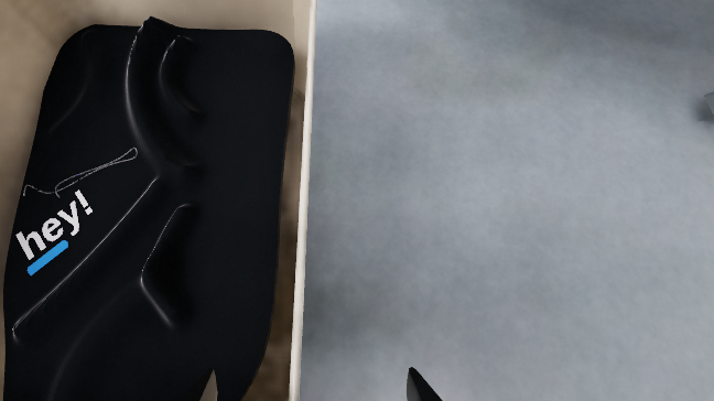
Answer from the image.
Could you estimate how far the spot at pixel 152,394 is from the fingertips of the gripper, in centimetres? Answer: The fingertips are 18.0 centimetres from the spot at pixel 152,394.
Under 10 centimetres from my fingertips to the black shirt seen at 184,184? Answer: No.
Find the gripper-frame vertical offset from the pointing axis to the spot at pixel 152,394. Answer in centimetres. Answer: The up/down move of the end effector in its own frame that lines it up with the spot at pixel 152,394 is 11.2 centimetres down.
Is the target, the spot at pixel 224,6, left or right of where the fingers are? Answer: Left, that's it.
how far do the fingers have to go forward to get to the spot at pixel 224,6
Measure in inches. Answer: Roughly 10.9 inches ahead of the tips.
